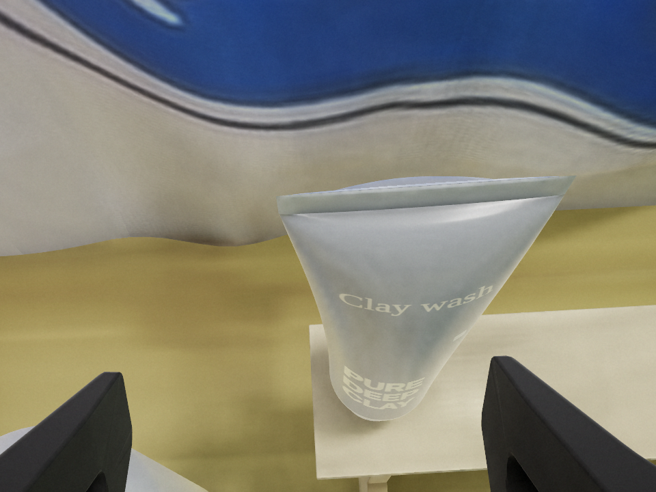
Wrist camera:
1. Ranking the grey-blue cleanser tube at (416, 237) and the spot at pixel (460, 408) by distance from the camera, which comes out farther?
The spot at pixel (460, 408)
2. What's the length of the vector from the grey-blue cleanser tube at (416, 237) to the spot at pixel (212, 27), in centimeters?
12.6 centimeters
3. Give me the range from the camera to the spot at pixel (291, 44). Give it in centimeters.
22.4 centimeters
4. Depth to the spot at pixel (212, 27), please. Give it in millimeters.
214 millimeters
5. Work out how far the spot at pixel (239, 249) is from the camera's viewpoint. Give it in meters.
0.386 meters
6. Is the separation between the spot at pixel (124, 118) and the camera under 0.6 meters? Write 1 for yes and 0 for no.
1
